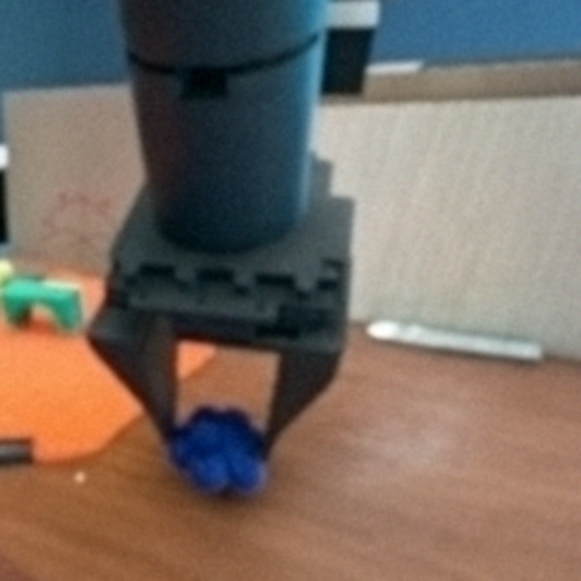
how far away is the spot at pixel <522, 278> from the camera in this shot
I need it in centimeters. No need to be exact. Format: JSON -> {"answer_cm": 39}
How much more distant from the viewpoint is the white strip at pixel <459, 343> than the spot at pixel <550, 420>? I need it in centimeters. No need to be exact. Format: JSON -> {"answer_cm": 9}
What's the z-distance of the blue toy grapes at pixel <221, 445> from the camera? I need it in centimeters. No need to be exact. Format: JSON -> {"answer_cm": 21}
